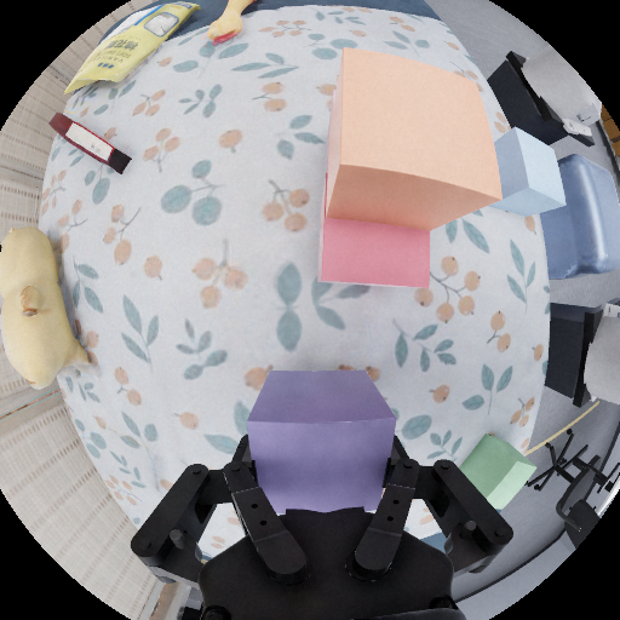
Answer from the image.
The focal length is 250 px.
> Which sits in front relative to the camera, the pink cube at <361, 251> or the spot at pixel <568, 394>?
The pink cube at <361, 251>.
> nearer the camera? the orange cube at <419, 128> or the dark red slab at <98, 151>
The orange cube.
> What's the camera depth reading for the yellow plush toy at <49, 349>? Give it in cm.
14.9 cm.
